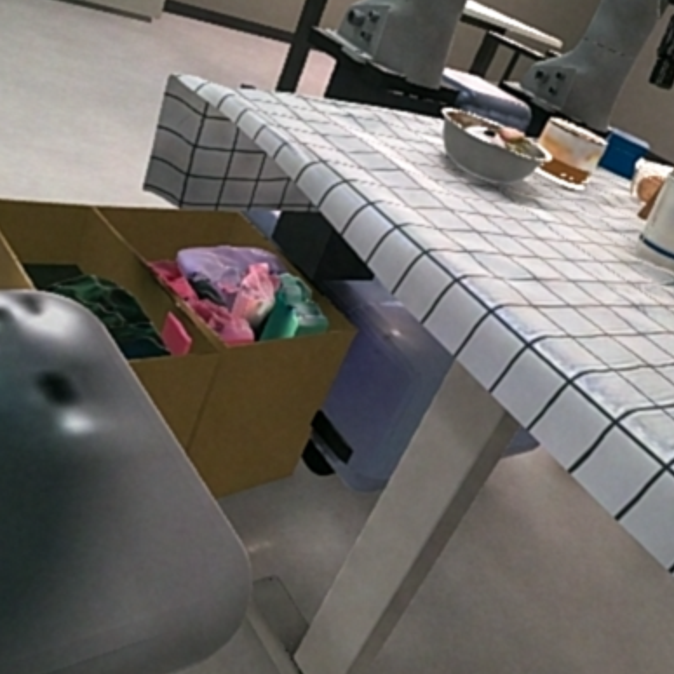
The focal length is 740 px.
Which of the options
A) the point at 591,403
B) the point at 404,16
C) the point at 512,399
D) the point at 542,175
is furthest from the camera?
the point at 404,16

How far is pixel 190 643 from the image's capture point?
0.500 meters

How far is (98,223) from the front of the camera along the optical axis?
1216 mm

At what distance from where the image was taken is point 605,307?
611 mm

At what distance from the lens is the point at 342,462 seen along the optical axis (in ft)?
4.123

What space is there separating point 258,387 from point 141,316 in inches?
8.06

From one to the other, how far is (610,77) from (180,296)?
0.919 m

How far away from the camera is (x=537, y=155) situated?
0.856 metres

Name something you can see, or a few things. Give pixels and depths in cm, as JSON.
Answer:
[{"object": "round food container", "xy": [566, 155], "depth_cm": 94.7}, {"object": "silver metal bowl", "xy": [476, 147], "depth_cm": 78.8}]

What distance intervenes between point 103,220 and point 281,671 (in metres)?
0.735

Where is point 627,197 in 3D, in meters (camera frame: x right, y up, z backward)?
(0.406, 0.195, -1.044)

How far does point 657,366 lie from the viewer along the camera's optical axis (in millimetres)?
542

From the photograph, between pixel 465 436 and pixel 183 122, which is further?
pixel 183 122

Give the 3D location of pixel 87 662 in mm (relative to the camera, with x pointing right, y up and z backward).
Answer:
(-151, -197, -454)

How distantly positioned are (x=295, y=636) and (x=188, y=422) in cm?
33.2

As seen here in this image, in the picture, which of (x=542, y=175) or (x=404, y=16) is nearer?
(x=542, y=175)

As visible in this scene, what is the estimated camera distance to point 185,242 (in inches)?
55.34

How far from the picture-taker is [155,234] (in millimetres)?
1348
